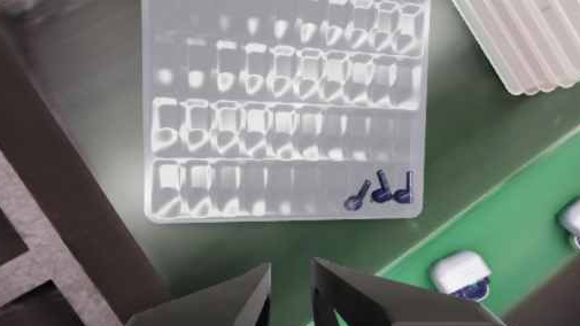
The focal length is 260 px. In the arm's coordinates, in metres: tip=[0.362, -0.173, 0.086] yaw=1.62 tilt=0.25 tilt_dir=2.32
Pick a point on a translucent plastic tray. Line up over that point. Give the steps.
Translucent plastic tray: pixel (286, 40)
Spot straight below the gripper: (258, 218)
Error right in the image ≈ 0.026 m
Error up in the image ≈ 0.166 m
Image right, in the arm's axes = (cos(yaw), sin(yaw)) = (cos(1.62), sin(1.62)) = (-0.049, 0.999)
Image up, in the arm's axes = (-sin(yaw), cos(yaw)) = (-0.999, -0.049)
Move = error right × image right + error up × image up = 0.026 × (-0.049, 0.999) + 0.166 × (-0.999, -0.049) = (-0.167, 0.018) m
Target = tip + move = (0.362, -0.173) + (-0.167, 0.018) = (0.195, -0.155) m
Length of the move = √((-0.167)² + 0.018²) = 0.168 m
Lined up already (within 0.02 m)? 0.168 ≥ 0.02, so no
